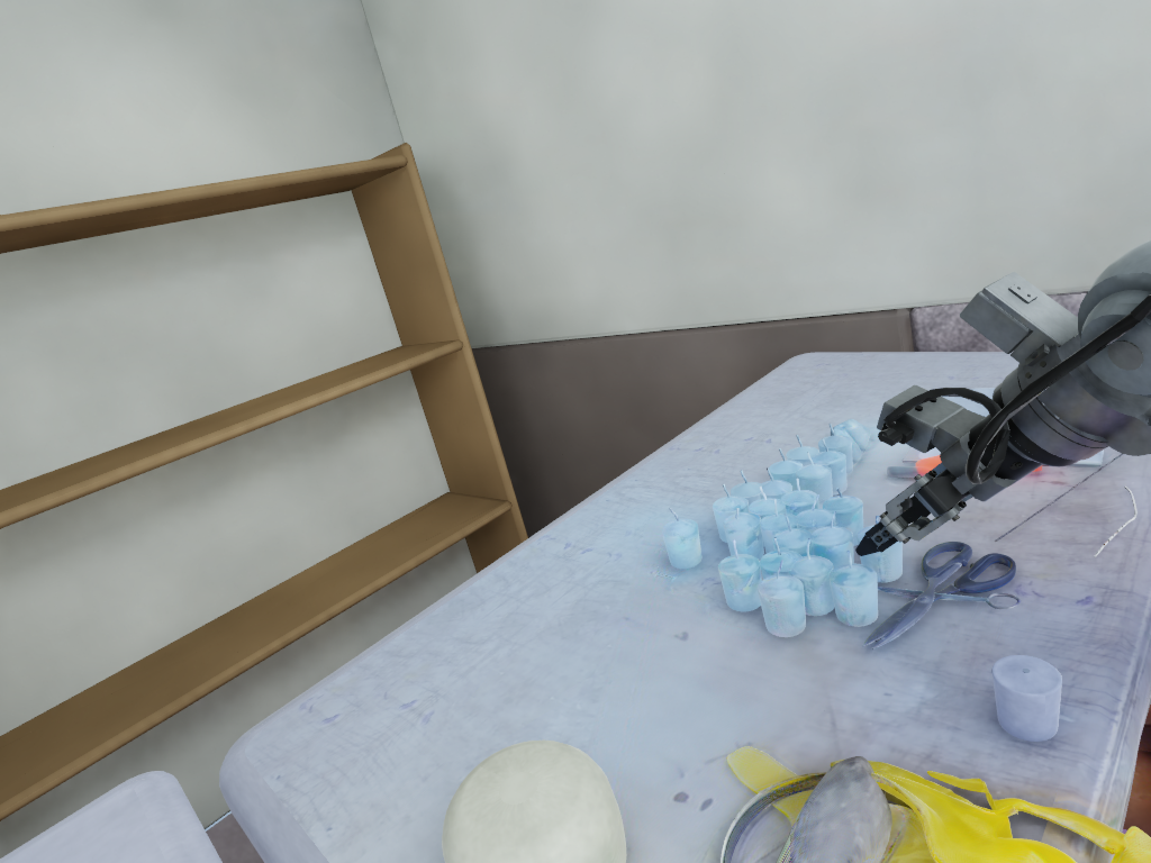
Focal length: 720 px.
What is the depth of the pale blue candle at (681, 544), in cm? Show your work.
Physical size ≈ 5.2 cm
Endpoints: (678, 518), (685, 568)
Size in the image = sqrt((685 - 678)^2 + (568 - 518)^2) = 50 px
Distance = focal length * physical size / size in the image = 720 * 5.2 / 50 = 74.9 cm
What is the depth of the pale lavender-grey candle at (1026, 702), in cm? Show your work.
Physical size ≈ 5.3 cm
Endpoints: (1026, 655), (1026, 740)
Size in the image = 740 - 655 = 85 px
Distance = focal length * physical size / size in the image = 720 * 5.3 / 85 = 44.9 cm
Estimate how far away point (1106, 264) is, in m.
1.03
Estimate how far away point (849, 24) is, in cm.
114.2
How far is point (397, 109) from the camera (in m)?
1.96
